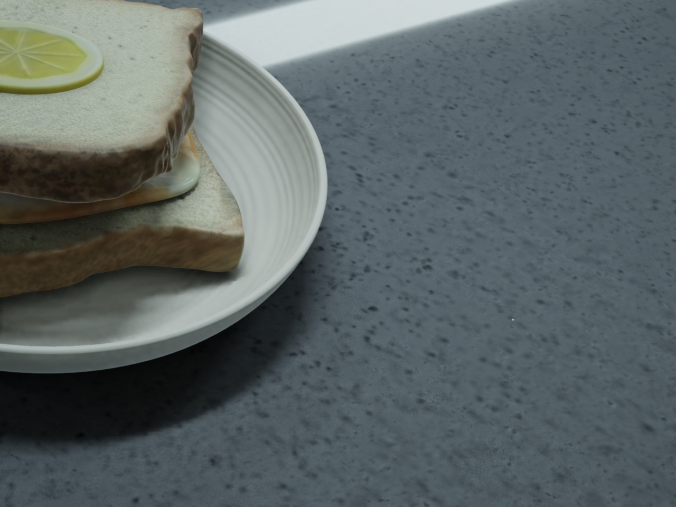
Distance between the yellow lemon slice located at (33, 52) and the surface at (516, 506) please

0.22m

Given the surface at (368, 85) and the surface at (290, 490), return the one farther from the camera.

The surface at (368, 85)

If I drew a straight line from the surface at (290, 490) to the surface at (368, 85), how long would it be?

0.22m

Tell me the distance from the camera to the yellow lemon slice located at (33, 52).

0.61m

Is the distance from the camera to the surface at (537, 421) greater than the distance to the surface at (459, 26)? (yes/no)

No

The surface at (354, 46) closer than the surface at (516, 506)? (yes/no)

No

